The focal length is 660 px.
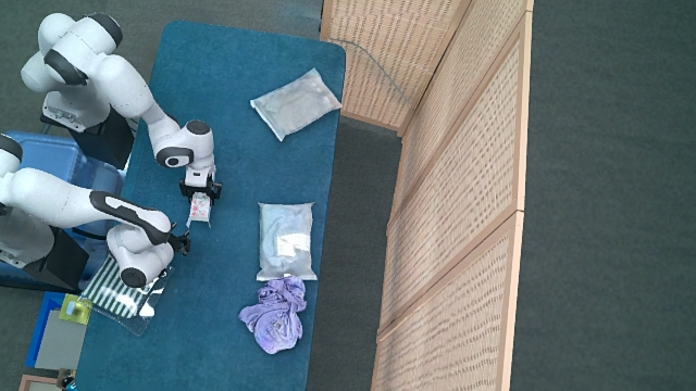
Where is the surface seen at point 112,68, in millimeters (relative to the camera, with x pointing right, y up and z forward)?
(-604, 325, 1699)

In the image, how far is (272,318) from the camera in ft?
6.88

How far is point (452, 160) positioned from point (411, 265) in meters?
0.53

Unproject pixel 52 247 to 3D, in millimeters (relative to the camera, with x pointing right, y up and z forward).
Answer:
(-966, -169, 2167)

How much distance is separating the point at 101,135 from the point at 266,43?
0.69 metres

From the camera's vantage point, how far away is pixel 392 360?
2.48m

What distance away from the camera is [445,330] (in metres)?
1.74

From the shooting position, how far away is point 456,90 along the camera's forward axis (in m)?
2.16

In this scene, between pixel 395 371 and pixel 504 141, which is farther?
pixel 395 371

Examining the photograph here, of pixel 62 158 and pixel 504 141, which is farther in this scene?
pixel 62 158

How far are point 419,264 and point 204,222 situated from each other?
29.23 inches

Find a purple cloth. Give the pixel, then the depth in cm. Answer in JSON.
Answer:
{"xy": [271, 326], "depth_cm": 208.4}

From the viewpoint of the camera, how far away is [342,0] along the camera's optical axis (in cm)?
242.5

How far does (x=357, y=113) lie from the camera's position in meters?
3.18

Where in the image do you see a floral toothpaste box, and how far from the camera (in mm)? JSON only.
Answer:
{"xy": [198, 203], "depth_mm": 2193}

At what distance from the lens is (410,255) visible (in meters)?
2.44

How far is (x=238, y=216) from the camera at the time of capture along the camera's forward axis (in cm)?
226.6

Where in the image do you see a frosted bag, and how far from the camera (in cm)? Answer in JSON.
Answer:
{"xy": [294, 251], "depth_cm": 219.9}

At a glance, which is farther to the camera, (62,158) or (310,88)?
(310,88)

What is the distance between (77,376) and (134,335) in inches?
7.94
